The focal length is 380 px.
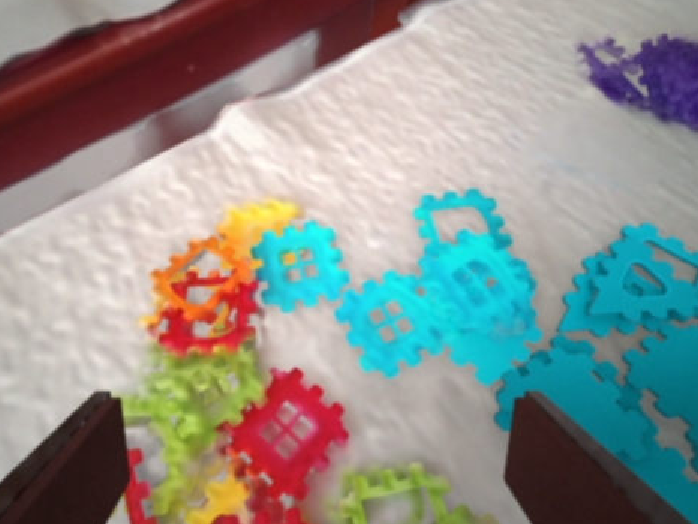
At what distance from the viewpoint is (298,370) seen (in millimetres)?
209

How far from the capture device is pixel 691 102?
0.977ft

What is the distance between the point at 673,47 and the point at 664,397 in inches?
10.11

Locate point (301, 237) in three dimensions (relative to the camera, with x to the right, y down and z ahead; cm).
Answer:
(-3.2, -1.6, 24.2)

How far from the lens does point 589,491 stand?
0.071 metres

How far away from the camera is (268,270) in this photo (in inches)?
9.07

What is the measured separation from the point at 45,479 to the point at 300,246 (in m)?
0.186

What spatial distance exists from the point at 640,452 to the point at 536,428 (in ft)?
0.489

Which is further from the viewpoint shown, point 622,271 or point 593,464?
point 622,271

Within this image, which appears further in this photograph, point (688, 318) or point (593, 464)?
point (688, 318)

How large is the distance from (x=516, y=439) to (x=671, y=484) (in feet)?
0.510

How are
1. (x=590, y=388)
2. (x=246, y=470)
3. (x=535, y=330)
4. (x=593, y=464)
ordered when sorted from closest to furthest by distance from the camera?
(x=593, y=464) < (x=246, y=470) < (x=590, y=388) < (x=535, y=330)

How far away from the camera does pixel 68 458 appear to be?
6.4 centimetres

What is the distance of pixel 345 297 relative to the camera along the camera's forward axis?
23.0cm

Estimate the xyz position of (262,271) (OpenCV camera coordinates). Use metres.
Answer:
(-0.055, 0.006, 0.230)

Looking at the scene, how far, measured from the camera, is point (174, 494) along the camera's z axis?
7.03 inches

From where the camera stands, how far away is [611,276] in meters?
0.236

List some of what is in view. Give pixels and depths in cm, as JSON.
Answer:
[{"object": "cyan plate", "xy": [689, 366], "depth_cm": 21.9}, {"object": "cyan window tile", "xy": [274, 268], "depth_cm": 23.1}]
